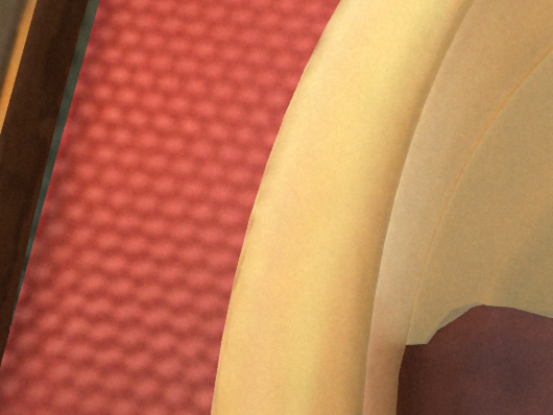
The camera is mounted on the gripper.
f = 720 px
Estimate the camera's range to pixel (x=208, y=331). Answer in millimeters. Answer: 231 mm.
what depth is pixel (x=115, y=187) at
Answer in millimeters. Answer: 244 mm.
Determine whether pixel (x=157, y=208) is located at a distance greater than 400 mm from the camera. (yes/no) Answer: No.
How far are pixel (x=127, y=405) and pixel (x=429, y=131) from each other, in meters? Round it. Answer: 0.14 m.
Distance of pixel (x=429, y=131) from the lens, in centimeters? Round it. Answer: 13 cm.
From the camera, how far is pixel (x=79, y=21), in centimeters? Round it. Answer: 26 cm.
